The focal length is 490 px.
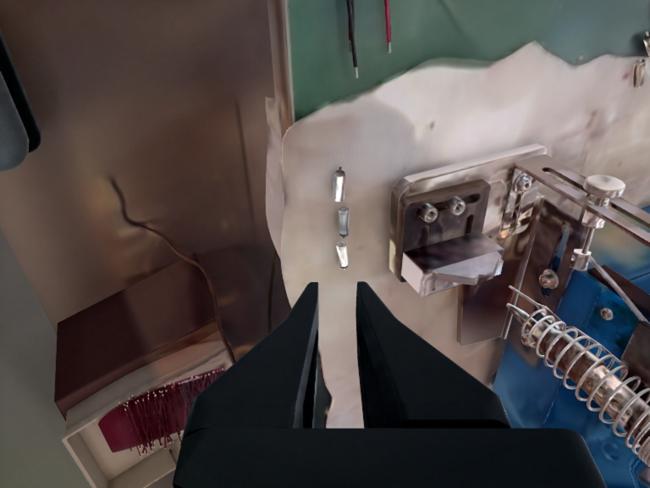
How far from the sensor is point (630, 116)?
0.288m

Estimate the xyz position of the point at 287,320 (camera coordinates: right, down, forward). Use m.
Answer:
(-0.010, 0.020, 0.128)

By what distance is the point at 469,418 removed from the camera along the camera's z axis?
87 mm

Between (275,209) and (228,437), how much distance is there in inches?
7.23

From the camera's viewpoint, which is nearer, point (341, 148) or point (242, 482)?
point (242, 482)

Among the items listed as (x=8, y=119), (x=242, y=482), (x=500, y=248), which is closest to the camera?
(x=242, y=482)

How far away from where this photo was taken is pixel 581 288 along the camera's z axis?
277 millimetres

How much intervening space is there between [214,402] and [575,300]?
0.253m

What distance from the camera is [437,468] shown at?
81 millimetres

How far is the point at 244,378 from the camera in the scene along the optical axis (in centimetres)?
9.8

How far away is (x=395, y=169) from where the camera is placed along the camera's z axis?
23.8 cm

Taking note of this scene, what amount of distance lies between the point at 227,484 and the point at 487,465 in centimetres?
4.2

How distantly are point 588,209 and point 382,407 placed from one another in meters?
0.143

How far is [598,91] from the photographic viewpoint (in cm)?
26.6

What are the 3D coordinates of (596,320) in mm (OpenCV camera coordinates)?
(148, 42, 269)

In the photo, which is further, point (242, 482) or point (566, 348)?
point (566, 348)

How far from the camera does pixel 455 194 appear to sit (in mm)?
244

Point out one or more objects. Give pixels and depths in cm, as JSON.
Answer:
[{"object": "small silver cylinder", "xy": [338, 175], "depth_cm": 22.2}]
